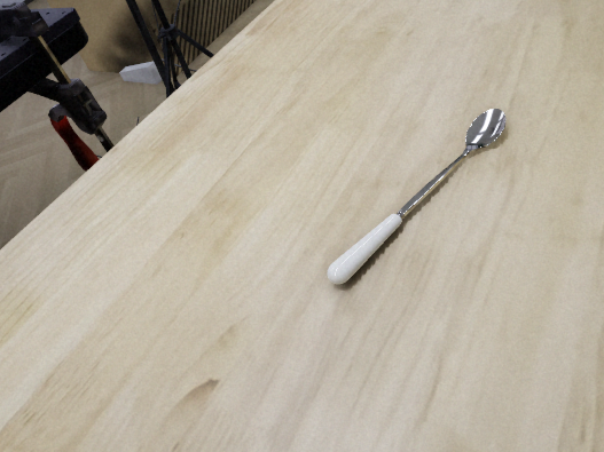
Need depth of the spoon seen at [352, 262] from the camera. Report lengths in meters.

0.253

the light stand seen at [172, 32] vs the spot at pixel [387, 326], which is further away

light stand seen at [172, 32]

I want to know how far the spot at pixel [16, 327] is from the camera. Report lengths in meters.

0.289

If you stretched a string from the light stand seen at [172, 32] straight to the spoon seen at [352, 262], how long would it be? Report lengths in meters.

1.244

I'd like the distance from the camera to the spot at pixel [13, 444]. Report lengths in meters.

0.234

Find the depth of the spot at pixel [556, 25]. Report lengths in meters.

0.389

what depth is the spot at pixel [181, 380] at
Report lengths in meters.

0.239

